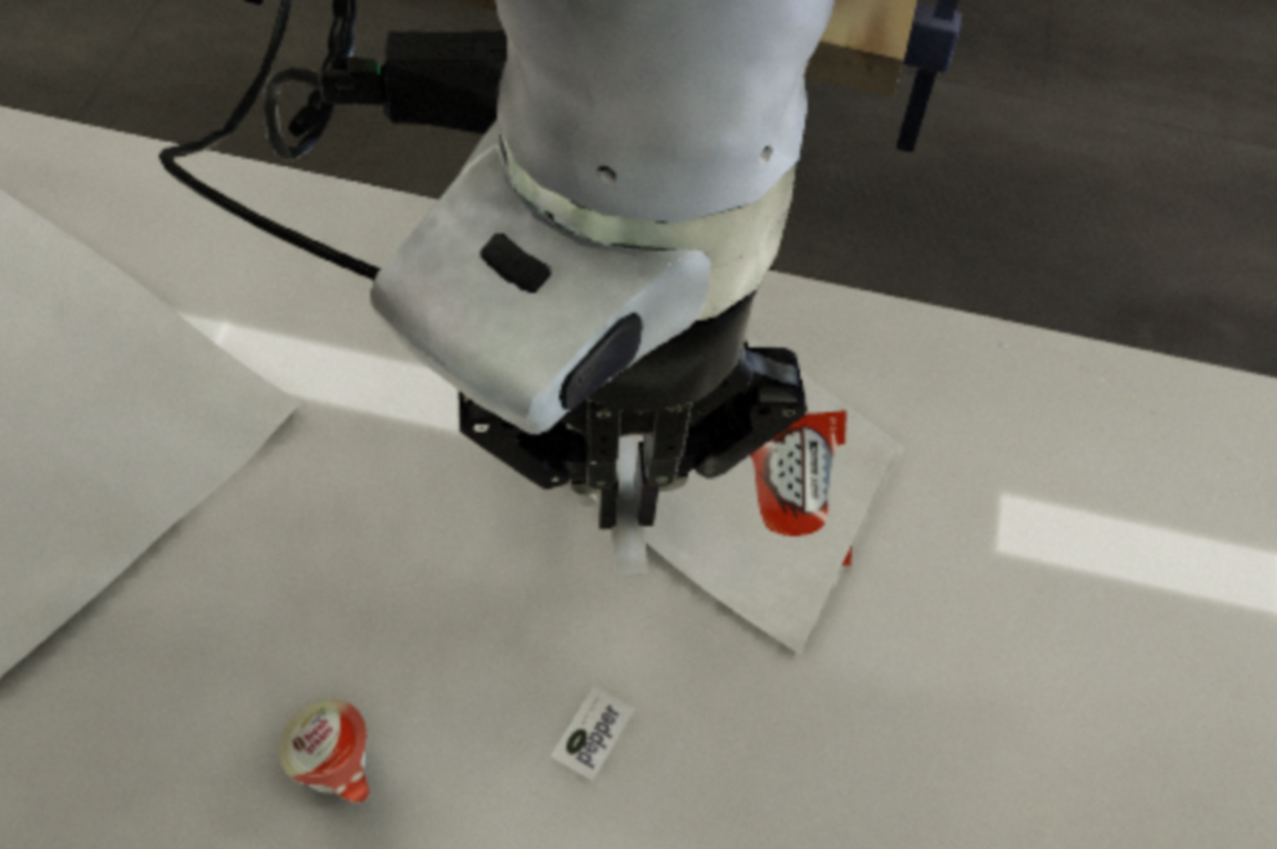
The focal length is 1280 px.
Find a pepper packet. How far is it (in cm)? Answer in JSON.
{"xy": [604, 718], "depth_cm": 54.3}
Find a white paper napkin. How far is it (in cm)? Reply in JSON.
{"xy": [786, 577], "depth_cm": 58.4}
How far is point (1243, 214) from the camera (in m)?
1.93
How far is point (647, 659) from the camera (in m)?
0.56
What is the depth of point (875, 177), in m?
1.91
